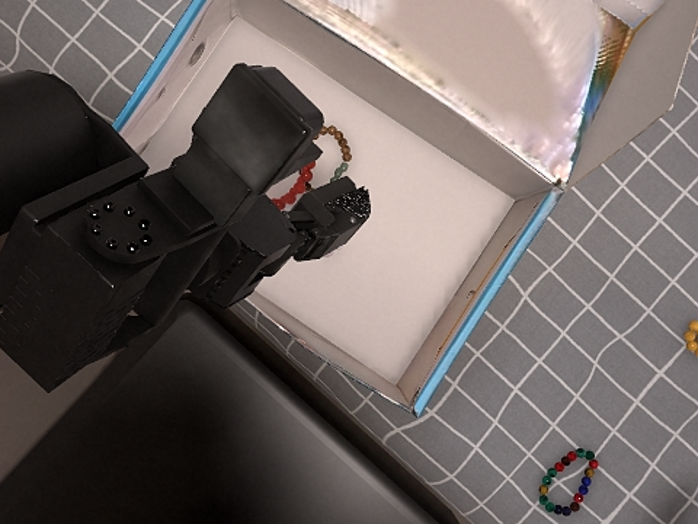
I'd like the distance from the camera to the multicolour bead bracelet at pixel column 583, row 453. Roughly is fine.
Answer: 82 centimeters
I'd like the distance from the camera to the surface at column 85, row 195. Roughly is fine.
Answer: 40 centimeters
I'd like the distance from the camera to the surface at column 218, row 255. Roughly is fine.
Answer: 46 centimeters
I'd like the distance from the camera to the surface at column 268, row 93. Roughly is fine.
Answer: 38 centimeters
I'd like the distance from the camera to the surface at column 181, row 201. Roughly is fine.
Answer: 40 centimeters
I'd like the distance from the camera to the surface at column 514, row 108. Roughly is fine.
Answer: 73 centimeters
